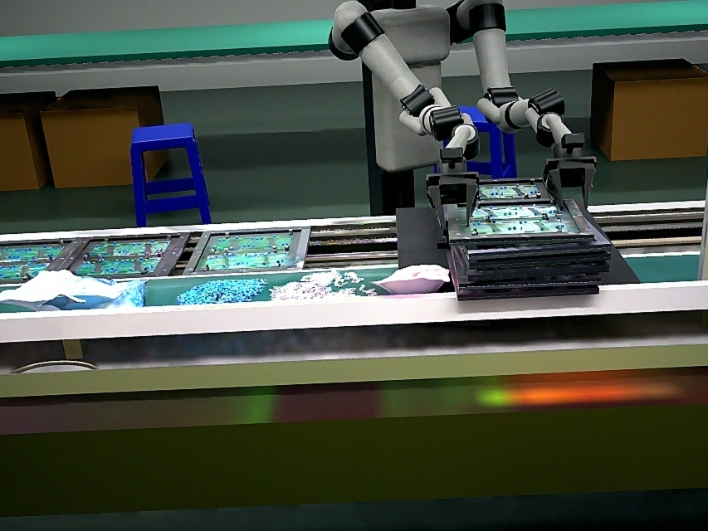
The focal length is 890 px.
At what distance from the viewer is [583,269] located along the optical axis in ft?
5.303

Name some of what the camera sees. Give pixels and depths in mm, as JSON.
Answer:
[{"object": "circuit board tray", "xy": [274, 255], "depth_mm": 2015}, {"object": "conveyor workbench", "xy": [323, 226], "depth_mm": 2155}, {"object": "green circuit board panel", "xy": [132, 247], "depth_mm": 2111}, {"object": "black fixture tray", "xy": [172, 253], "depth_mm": 2047}]

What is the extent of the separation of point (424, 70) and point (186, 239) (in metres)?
0.734

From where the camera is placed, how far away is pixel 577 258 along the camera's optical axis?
1617 millimetres

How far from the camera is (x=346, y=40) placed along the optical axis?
208.3cm

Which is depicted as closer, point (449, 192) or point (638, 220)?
point (449, 192)

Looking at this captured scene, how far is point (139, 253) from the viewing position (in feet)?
6.806

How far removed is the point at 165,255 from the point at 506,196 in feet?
2.588

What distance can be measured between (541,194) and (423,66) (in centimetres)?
49.2

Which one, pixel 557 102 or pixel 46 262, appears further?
pixel 46 262

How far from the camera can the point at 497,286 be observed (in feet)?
5.345

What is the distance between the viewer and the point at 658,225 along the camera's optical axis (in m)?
2.131

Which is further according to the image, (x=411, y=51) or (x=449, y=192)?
(x=411, y=51)

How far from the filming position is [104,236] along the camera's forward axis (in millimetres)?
2178

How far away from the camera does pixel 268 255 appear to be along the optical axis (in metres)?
2.016

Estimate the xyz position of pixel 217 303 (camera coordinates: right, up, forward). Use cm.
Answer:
(-27.1, -7.5, 177.6)

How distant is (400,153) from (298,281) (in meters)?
0.619

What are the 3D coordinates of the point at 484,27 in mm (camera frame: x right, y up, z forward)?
(317, 579, 2168)
